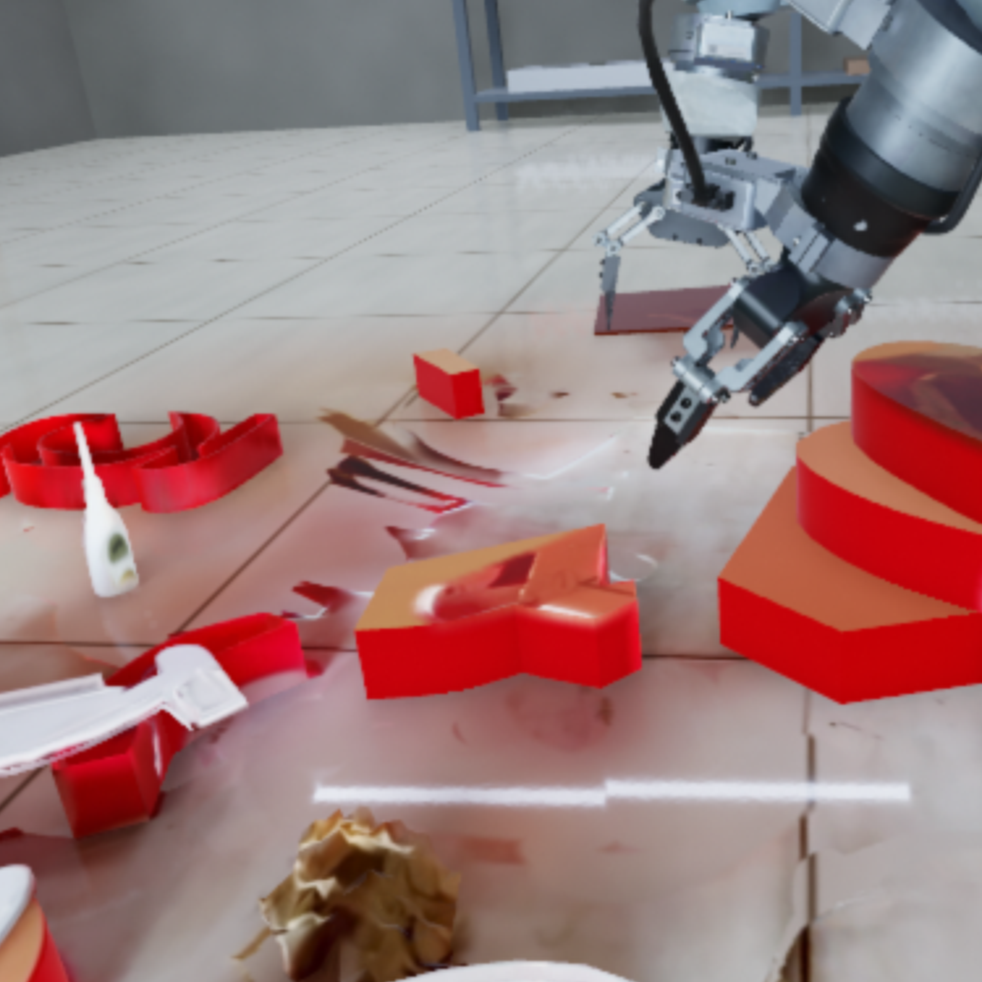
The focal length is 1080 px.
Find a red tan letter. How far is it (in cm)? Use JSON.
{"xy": [462, 627], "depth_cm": 61.0}
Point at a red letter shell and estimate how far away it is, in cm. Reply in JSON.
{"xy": [195, 475], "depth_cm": 88.6}
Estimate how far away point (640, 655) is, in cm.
63.1
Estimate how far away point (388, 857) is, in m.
0.46
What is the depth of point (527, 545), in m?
0.69
